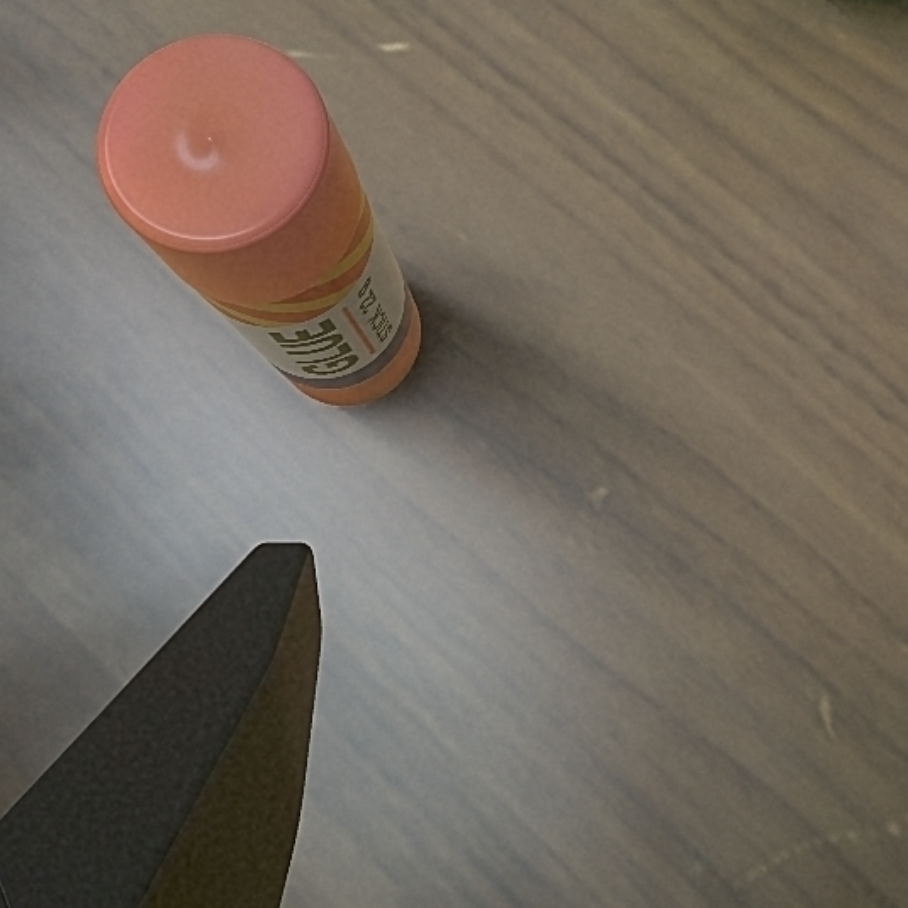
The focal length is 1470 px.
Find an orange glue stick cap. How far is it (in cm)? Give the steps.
Pixel: (218, 163)
Opposite edges: (135, 67), (334, 266)
Apparent span = √((334 - 135)² + (266 - 67)²) = 281 px
Actual span ≈ 3.5 cm
Depth = focal length × actual span / apparent span = 1470 × 3.5 / 281 = 18.3 cm
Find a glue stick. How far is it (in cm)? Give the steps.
Pixel: (331, 326)
Opposite edges: (266, 358), (400, 271)
Apparent span = √((400 - 266)² + (358 - 271)²) = 160 px
Actual span ≈ 2.5 cm
Depth = focal length × actual span / apparent span = 1470 × 2.5 / 160 = 23.0 cm
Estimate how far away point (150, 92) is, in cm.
17.0
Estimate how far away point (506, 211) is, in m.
0.275
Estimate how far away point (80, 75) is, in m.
0.283
